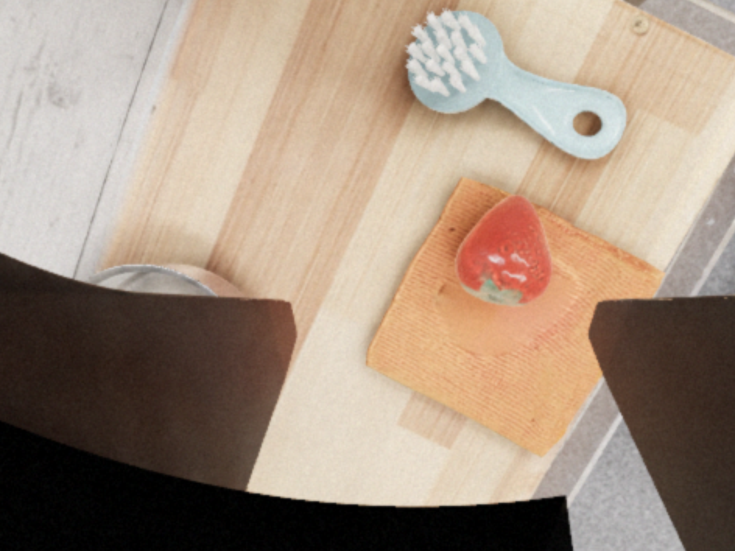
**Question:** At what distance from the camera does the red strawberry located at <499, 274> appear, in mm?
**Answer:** 178mm.

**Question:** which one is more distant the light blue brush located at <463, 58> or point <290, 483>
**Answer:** Point <290, 483>.

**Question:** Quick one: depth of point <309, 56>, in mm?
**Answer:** 222mm.

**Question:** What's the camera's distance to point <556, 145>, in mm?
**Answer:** 204mm.

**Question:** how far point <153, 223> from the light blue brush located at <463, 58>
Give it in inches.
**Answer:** 6.6in.

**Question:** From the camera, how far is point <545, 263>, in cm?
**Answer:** 18.1cm.

